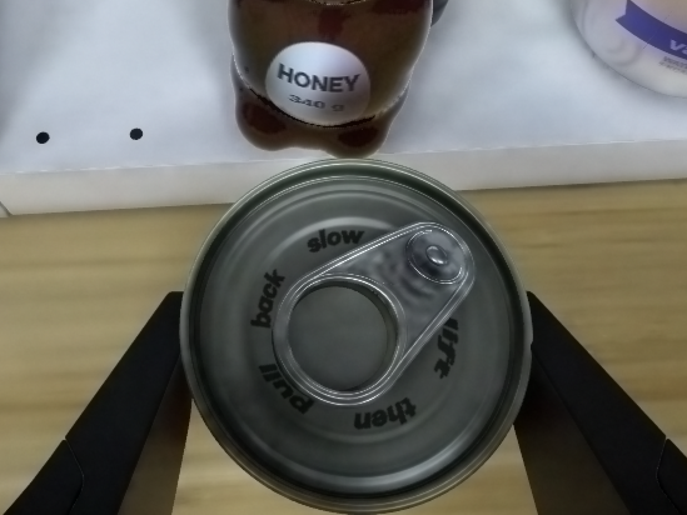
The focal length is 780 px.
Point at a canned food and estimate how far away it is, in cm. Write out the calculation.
Position in the image: (285, 315)
Edge pixels: (180, 336), (532, 336)
Apparent size = 532 - 180 = 352 px
True size ≈ 5.4 cm
Depth = focal length · true size / apparent size = 780 · 5.4 / 352 = 12.0 cm
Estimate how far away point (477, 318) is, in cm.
12.4
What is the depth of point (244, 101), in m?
0.248
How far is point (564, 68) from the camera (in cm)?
28.6
